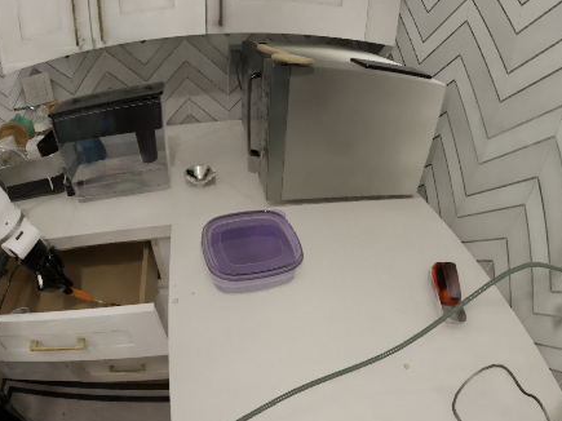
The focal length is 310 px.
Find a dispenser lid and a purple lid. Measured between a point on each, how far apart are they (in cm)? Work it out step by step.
Dispenser lid: at (113, 94), depth ≈ 62.5 cm
Purple lid: at (247, 252), depth ≈ 52.8 cm
Offset across the image ≈ 48.7 cm
Depth offset = 62.5 - 52.8 = 9.7 cm
Distance = √(offset across the image² + depth offset²) = √(48.7² + 9.7²) = 49.7 cm
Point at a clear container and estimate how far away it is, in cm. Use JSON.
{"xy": [88, 147], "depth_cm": 64.5}
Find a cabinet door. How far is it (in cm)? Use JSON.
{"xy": [30, 5], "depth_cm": 49.4}
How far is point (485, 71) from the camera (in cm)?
48.0
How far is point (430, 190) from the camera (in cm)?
75.7
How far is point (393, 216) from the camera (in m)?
0.726
